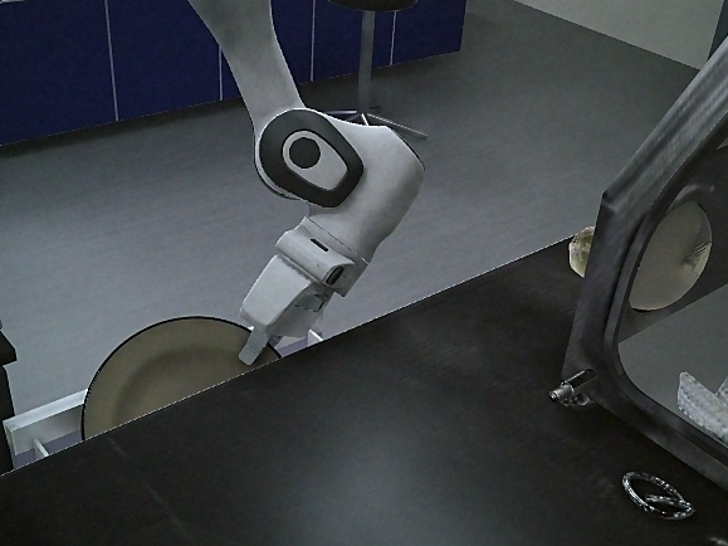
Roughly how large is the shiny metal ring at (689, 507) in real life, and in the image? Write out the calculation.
Actual size ≈ 6.4 cm
Edge pixels: (624, 475), (686, 517)
Size in pixels = sqrt((686 - 624)^2 + (517 - 475)^2) = 75 px
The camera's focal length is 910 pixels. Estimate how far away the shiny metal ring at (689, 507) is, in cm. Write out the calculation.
Distance = focal length * actual size / size in pixels = 910 * 6.4 / 75 = 77.7 cm
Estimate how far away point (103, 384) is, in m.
0.968
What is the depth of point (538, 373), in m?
0.968
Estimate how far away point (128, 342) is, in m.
0.985
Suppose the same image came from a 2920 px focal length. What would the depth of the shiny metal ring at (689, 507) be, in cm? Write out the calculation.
Distance = focal length * actual size / size in pixels = 2920 * 6.4 / 75 = 249.2 cm
